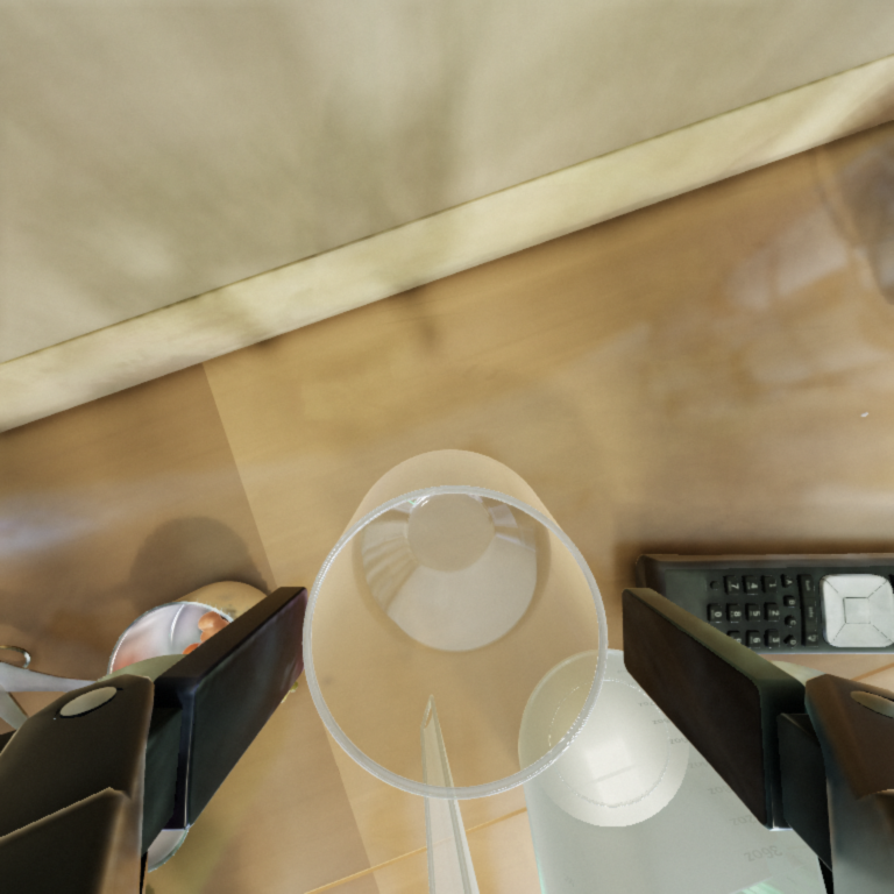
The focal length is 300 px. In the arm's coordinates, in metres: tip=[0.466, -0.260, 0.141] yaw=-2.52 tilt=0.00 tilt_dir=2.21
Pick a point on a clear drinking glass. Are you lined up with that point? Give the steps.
Clear drinking glass: pixel (402, 610)
Spot straight below the gripper: (455, 537)
Error right in the image ≈ -0.027 m
Error up in the image ≈ -0.030 m
Image right, in the arm's axes = (cos(yaw), sin(yaw)) = (cos(-2.52), sin(-2.52)) = (-0.813, -0.582)
Image up, in the arm's axes = (-sin(yaw), cos(yaw)) = (0.582, -0.813)
Move = error right × image right + error up × image up = -0.027 × (-0.813, -0.582) + (-0.030) × (0.582, -0.813) = (0.004, 0.040) m
Goal = tip + move = (0.466, -0.260) + (0.004, 0.040) = (0.470, -0.220) m
Distance to move = √(0.004² + 0.040²) = 0.040 m
Lined up (within 0.02 m)? 0.040 ≥ 0.02, so no
